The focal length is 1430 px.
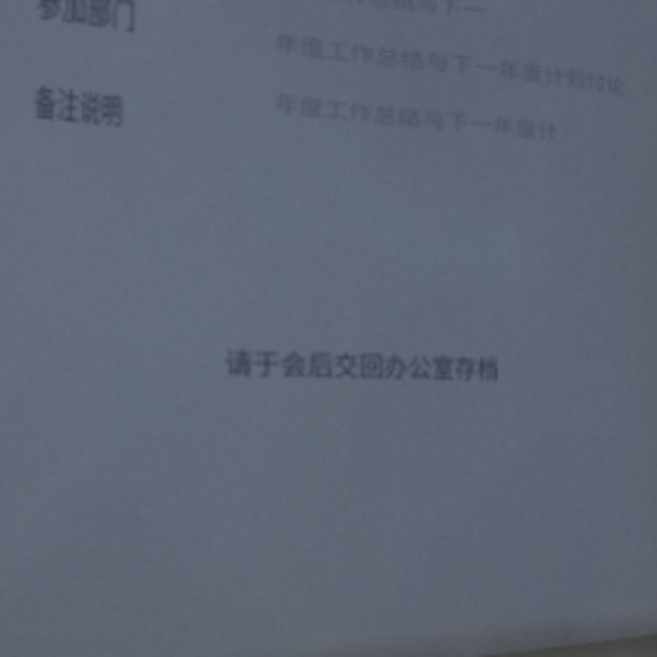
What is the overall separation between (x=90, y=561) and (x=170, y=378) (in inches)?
1.57

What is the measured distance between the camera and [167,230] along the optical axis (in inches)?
11.46

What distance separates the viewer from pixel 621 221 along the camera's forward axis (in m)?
0.351

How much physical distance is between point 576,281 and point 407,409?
0.185 feet

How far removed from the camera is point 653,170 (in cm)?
35.6

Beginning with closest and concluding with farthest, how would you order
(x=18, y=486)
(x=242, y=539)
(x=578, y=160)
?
(x=18, y=486) → (x=242, y=539) → (x=578, y=160)

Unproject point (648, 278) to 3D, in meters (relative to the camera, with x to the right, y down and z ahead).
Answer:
(0.078, -0.012, 0.356)

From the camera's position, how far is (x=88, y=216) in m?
0.282

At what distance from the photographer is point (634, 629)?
0.353 metres

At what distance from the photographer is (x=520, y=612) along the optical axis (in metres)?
0.337

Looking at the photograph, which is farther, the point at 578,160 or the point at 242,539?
the point at 578,160

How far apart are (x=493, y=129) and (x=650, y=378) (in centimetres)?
7.6

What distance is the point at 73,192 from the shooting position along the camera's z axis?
28.0 centimetres

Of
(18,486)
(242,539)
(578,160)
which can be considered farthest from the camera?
(578,160)

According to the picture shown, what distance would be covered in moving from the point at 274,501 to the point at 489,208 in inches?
3.34

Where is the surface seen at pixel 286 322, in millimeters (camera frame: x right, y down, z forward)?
(-9, -1, 304)

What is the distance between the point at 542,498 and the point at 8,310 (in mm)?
137

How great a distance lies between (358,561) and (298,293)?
0.059 m

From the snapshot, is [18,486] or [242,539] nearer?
[18,486]

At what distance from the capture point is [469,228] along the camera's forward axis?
12.90 inches

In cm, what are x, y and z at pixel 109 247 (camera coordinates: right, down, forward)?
(-4.4, -1.6, 28.5)

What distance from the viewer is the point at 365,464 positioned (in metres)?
0.313
